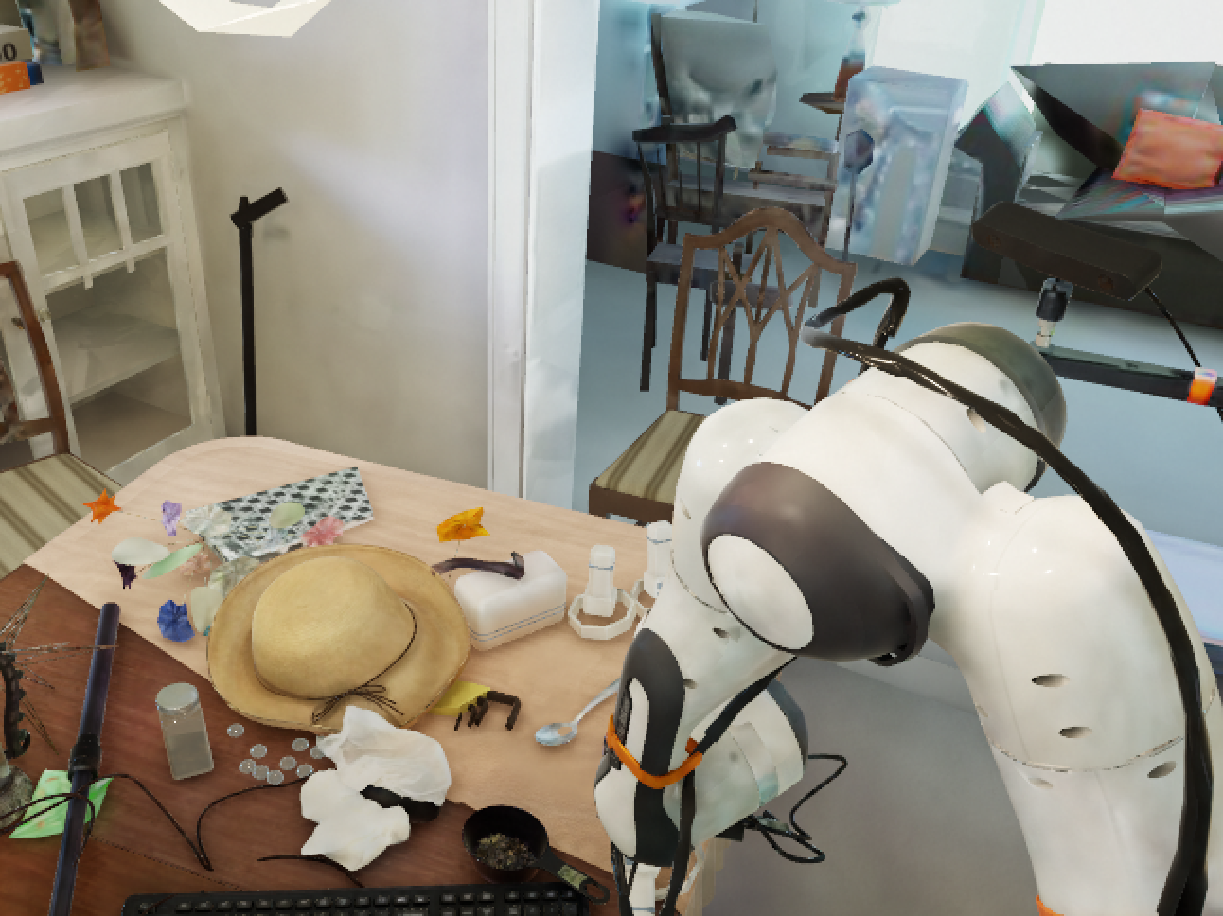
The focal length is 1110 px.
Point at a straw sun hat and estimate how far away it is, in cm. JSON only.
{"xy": [334, 629], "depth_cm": 127.1}
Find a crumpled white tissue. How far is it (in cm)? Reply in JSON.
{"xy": [345, 820], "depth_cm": 117.8}
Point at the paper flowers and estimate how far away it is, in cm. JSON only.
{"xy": [125, 549], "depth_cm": 139.8}
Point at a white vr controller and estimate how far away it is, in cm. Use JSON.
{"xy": [602, 555], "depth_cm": 144.2}
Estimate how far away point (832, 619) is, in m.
0.513
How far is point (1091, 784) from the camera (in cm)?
52.0
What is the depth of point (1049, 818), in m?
0.547
